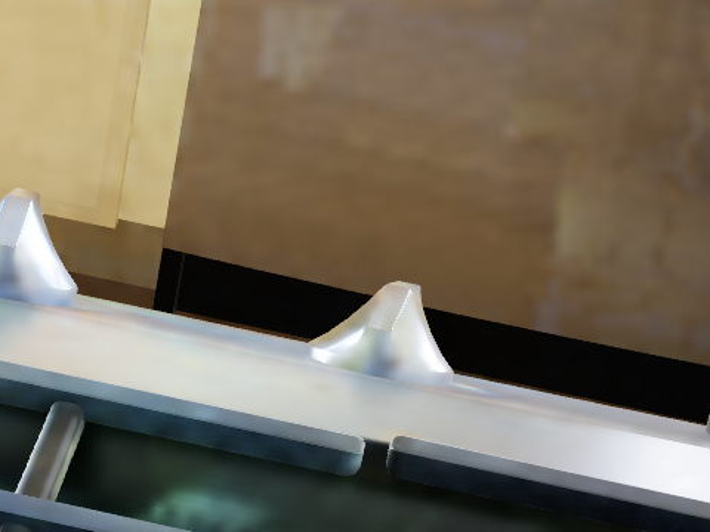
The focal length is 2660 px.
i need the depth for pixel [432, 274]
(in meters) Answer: 2.48 m.
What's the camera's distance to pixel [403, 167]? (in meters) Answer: 2.43 m.
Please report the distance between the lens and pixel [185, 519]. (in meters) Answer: 0.76 m.
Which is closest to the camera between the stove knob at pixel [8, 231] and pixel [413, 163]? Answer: The stove knob at pixel [8, 231].
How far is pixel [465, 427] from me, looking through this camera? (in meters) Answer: 0.78 m.
